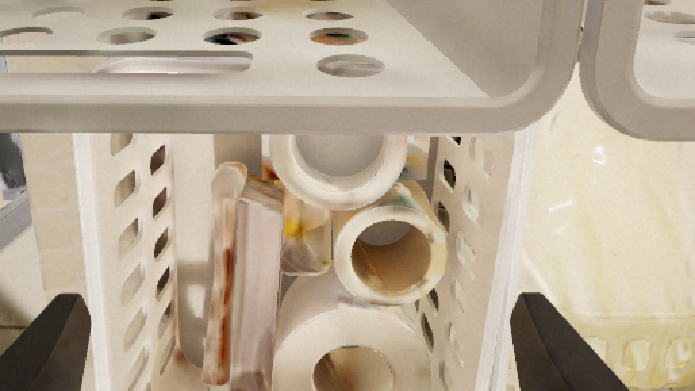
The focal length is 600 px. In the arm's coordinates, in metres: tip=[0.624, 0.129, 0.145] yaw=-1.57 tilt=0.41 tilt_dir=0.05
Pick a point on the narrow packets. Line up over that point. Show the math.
Narrow packets: at (234, 348)
Going straight down, the gripper lands at: (310, 159)
Error right in the picture ≈ -0.029 m
Error up in the picture ≈ -0.072 m
Picture right, in the arm's axes = (cos(yaw), sin(yaw)) = (cos(-1.57), sin(-1.57)) = (0.001, -1.000)
Picture up, in the arm's axes = (-sin(yaw), cos(yaw)) = (1.000, 0.001)
Move = error right · picture right + error up · picture up = -0.029 · (0.001, -1.000) + (-0.072) · (1.000, 0.001) = (-0.072, 0.029) m
Goal = tip + move = (0.624, 0.129) + (-0.072, 0.029) = (0.552, 0.158) m
Distance to move = √((-0.072)² + 0.029²) = 0.078 m
Lined up before the move (within 0.02 m)? 0.078 ≥ 0.02, so no
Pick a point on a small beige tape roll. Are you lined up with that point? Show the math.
Small beige tape roll: at (415, 259)
Going straight down, the gripper lands at: (310, 159)
Error right in the picture ≈ 0.040 m
Error up in the picture ≈ -0.037 m
Picture right, in the arm's axes = (cos(yaw), sin(yaw)) = (cos(-1.57), sin(-1.57)) = (0.001, -1.000)
Picture up, in the arm's axes = (-sin(yaw), cos(yaw)) = (1.000, 0.001)
Move = error right · picture right + error up · picture up = 0.040 · (0.001, -1.000) + (-0.037) · (1.000, 0.001) = (-0.037, -0.040) m
Goal = tip + move = (0.624, 0.129) + (-0.037, -0.040) = (0.587, 0.089) m
Distance to move = √((-0.037)² + (-0.040)²) = 0.054 m
Lined up (within 0.02 m)? 0.054 ≥ 0.02, so no
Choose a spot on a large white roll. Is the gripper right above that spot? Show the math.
Large white roll: at (303, 371)
Going straight down, the gripper lands at: (310, 159)
Error right in the picture ≈ -0.002 m
Error up in the picture ≈ -0.076 m
Picture right, in the arm's axes = (cos(yaw), sin(yaw)) = (cos(-1.57), sin(-1.57)) = (0.001, -1.000)
Picture up, in the arm's axes = (-sin(yaw), cos(yaw)) = (1.000, 0.001)
Move = error right · picture right + error up · picture up = -0.002 · (0.001, -1.000) + (-0.076) · (1.000, 0.001) = (-0.076, 0.002) m
Goal = tip + move = (0.624, 0.129) + (-0.076, 0.002) = (0.548, 0.131) m
Distance to move = √((-0.076)² + 0.002²) = 0.076 m
Lined up (within 0.02 m)? 0.076 ≥ 0.02, so no
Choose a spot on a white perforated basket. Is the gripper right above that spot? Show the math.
White perforated basket: at (436, 48)
Going straight down, the gripper lands at: (310, 159)
Error right in the picture ≈ 0.031 m
Error up in the picture ≈ 0.047 m
Picture right, in the arm's axes = (cos(yaw), sin(yaw)) = (cos(-1.57), sin(-1.57)) = (0.001, -1.000)
Picture up, in the arm's axes = (-sin(yaw), cos(yaw)) = (1.000, 0.001)
Move = error right · picture right + error up · picture up = 0.031 · (0.001, -1.000) + 0.047 · (1.000, 0.001) = (0.047, -0.031) m
Goal = tip + move = (0.624, 0.129) + (0.047, -0.031) = (0.671, 0.098) m
Distance to move = √(0.047² + (-0.031)²) = 0.056 m
Lined up (within 0.02 m)? 0.056 ≥ 0.02, so no
